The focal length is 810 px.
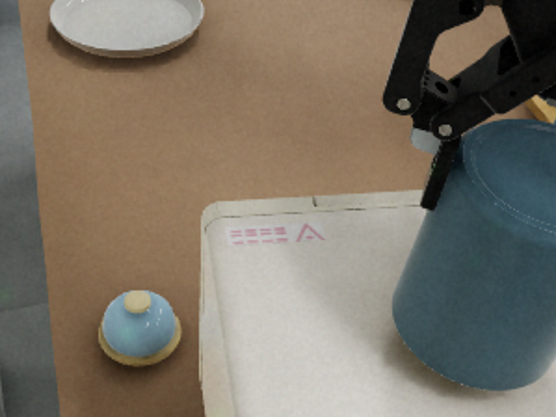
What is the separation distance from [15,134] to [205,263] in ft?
5.768

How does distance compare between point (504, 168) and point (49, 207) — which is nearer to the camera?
point (504, 168)

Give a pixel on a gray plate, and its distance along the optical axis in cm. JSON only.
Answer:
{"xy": [106, 6], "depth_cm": 102.7}

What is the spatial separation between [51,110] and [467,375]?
627 millimetres

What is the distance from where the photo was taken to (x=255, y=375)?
376 mm

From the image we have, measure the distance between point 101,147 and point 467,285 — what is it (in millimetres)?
560

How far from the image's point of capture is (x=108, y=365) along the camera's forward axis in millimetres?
618

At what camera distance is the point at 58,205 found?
2.469 ft

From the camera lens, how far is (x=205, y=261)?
1.545 ft

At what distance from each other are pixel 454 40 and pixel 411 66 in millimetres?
757

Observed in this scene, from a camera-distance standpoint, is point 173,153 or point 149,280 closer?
point 149,280

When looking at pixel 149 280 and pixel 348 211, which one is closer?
pixel 348 211

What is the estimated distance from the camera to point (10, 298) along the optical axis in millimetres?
1653

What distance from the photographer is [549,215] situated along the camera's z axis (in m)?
0.313

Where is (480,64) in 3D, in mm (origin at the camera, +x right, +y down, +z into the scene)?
(77, -55, 317)

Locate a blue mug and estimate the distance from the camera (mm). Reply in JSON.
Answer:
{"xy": [538, 257], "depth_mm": 309}

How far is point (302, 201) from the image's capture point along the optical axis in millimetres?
470

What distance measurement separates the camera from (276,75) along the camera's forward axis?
3.086ft

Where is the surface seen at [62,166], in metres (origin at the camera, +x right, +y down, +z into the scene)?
(-0.214, -0.042, 0.795)
